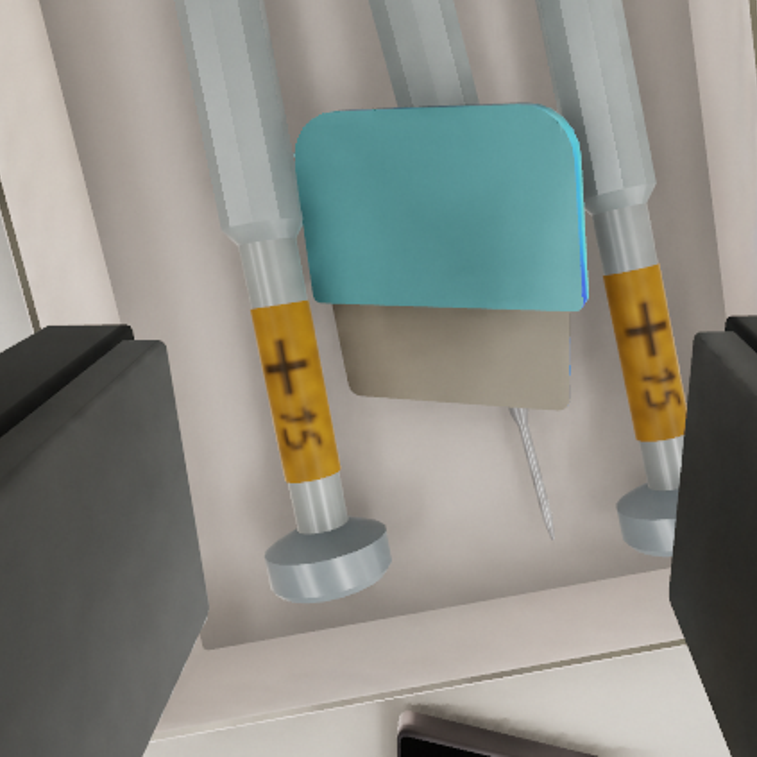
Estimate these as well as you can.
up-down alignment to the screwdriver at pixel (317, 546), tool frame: Down 29 millimeters.
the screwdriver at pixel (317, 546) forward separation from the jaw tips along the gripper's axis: 33 millimeters.
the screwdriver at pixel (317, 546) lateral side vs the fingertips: Left.
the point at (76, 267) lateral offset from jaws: Left 51 millimeters.
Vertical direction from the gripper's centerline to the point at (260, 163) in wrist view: Up.
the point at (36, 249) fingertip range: 66 millimeters.
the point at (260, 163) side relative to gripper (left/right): Left.
